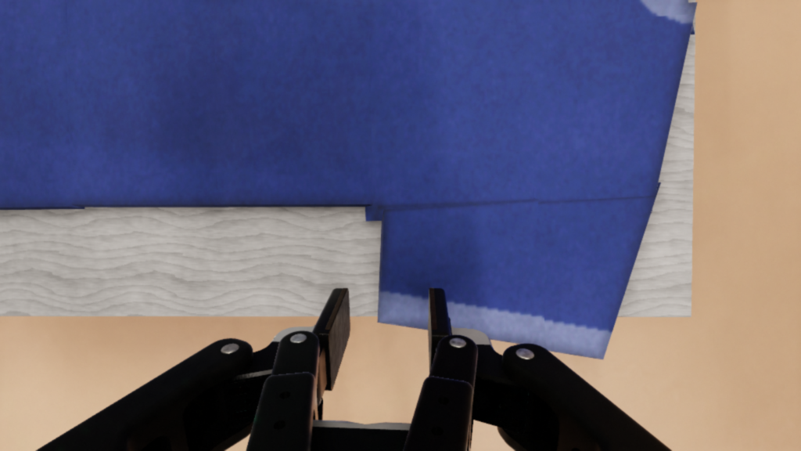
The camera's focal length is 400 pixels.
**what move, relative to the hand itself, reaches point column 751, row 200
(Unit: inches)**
right by 8.8 inches; up by 1.0 inches; forward by 4.2 inches

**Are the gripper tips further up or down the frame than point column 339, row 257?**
down

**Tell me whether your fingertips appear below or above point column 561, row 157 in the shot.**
below

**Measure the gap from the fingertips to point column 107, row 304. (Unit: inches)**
5.7 inches

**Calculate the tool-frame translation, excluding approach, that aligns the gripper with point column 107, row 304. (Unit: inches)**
left by 5.6 inches; down by 0.5 inches

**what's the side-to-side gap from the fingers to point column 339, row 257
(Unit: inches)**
left by 1.0 inches

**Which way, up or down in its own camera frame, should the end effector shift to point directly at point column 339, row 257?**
up

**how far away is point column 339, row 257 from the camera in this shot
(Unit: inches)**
7.5 inches

